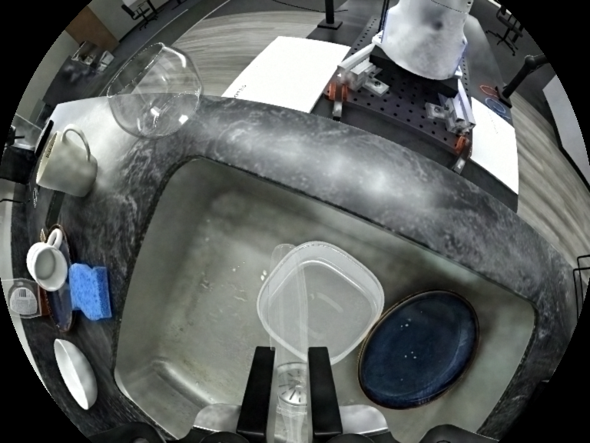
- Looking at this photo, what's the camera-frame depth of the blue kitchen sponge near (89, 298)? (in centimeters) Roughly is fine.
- 17 centimeters
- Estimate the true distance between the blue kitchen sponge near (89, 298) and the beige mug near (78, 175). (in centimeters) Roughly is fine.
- 20 centimeters
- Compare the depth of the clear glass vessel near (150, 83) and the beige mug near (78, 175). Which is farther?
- the beige mug
